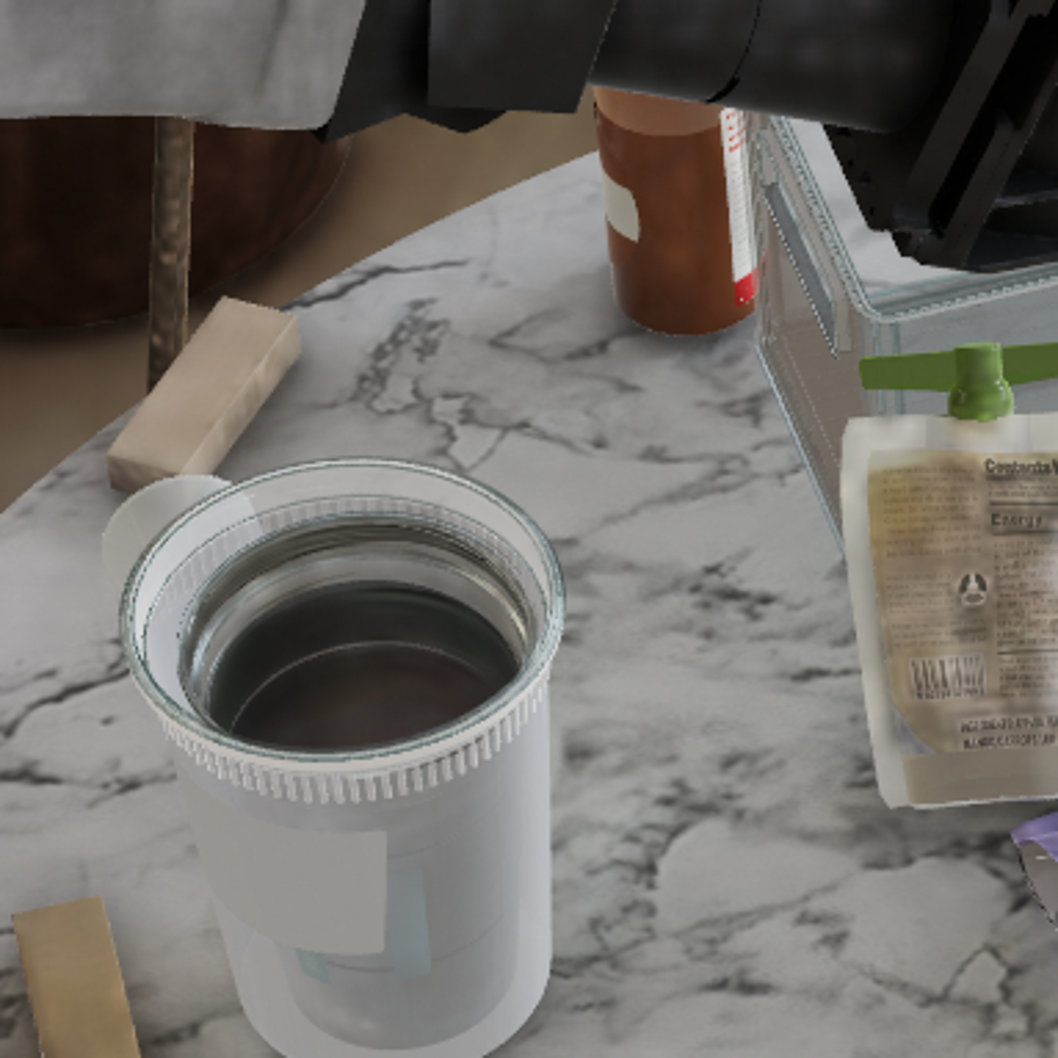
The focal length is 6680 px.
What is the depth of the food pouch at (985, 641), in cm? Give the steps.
True size ~ 10.6 cm
Edge pixels: (977, 420), (992, 800)
Size in pixels = sqrt((992 - 977)**2 + (800 - 420)**2) = 380 px
Depth = focal length * true size / size in pixels = 6680 * 10.6 / 380 = 186.3 cm
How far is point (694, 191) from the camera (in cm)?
199.0
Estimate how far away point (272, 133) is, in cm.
316.7
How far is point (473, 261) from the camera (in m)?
2.06
